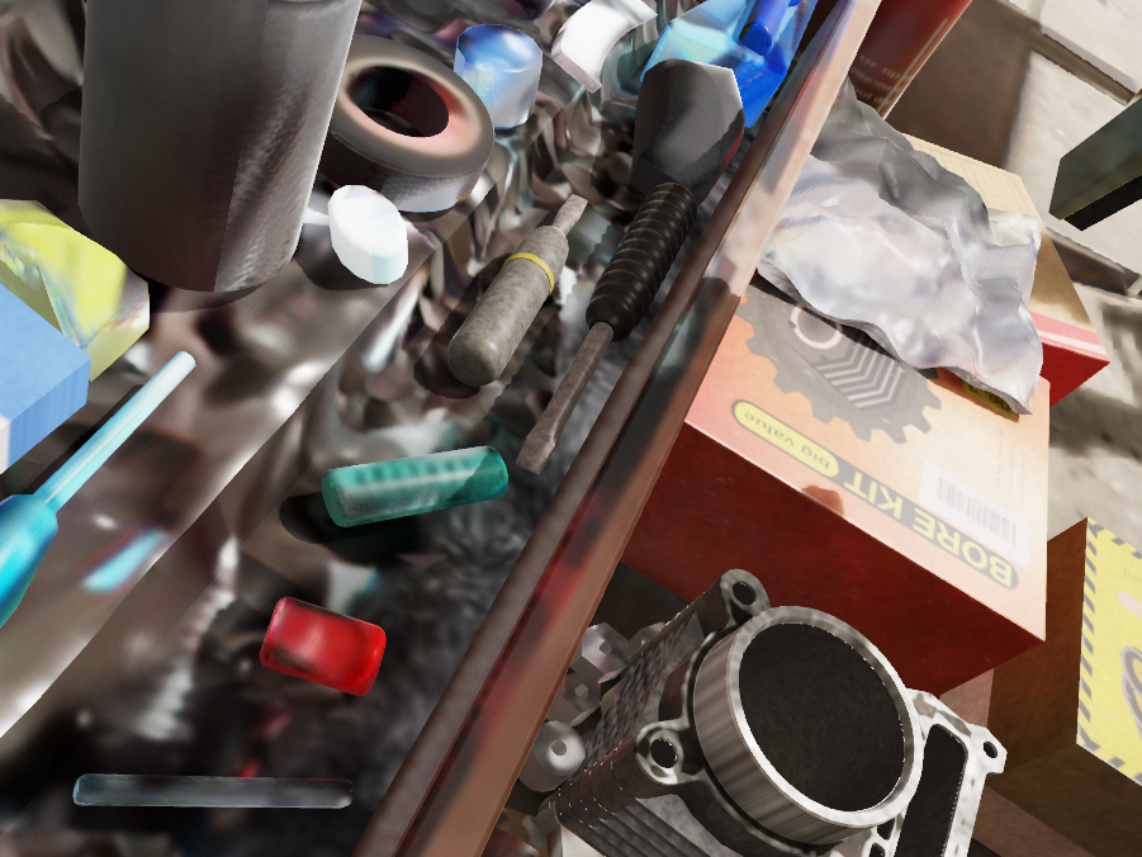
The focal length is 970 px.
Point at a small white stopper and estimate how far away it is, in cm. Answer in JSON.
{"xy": [372, 236], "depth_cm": 28.5}
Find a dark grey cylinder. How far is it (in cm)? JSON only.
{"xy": [218, 136], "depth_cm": 22.3}
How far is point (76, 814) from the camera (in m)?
0.208
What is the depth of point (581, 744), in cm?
34.4
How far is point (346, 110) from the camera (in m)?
0.304
